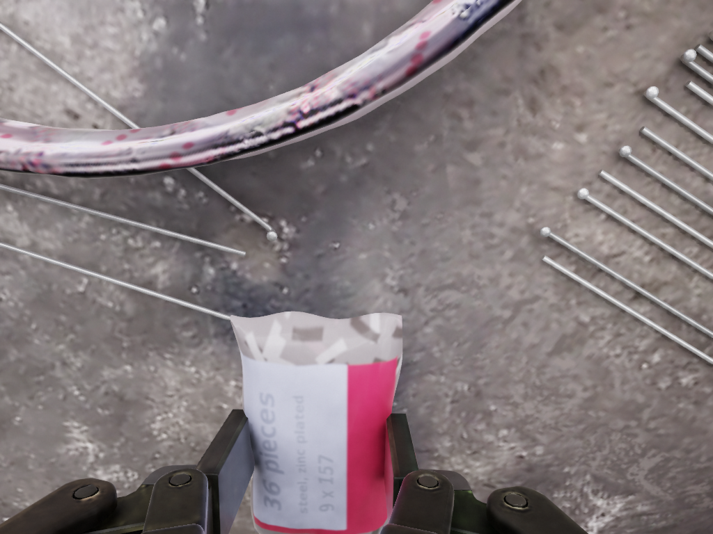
claw alignment to the thin metal rod at pixel (43, 258) - 14.6 cm left, then 4.8 cm up.
fingertip advance needed to reach the thin metal rod at pixel (43, 258) - 9.1 cm.
